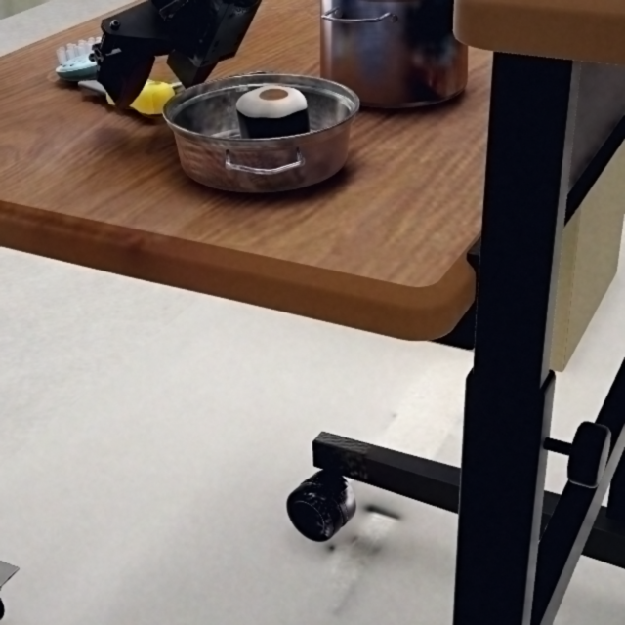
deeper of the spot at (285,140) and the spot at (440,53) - The spot at (440,53).
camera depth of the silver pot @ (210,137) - 51.5 centimeters.
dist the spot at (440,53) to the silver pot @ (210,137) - 17.8 centimeters.
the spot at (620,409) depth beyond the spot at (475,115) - 23.8 centimeters.
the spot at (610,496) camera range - 108.8 centimeters.
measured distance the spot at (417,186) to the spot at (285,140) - 7.3 centimeters.
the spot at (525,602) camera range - 55.3 centimeters.
